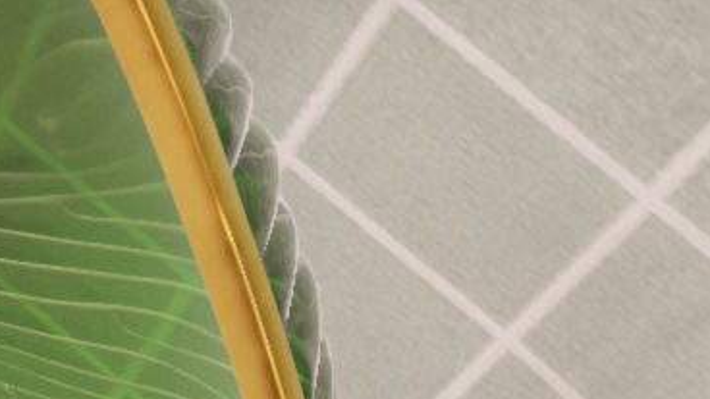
Operator: I'm wondering how far the surface at column 523, row 172 is from the surface at column 516, row 141. Measure in mm.
Robot: 5 mm
Operator: How far away from the viewer does the surface at column 336, row 99 sit?
[A] 212 mm
[B] 114 mm
[C] 395 mm
[D] 61 mm
Robot: A
Operator: Guess how far the surface at column 286, row 195 is from the lens.
[A] 228 mm
[B] 105 mm
Robot: A
Operator: Give the 3D distance separating the surface at column 334, row 226 and the surface at column 286, row 195. Measure in mm.
Robot: 10 mm
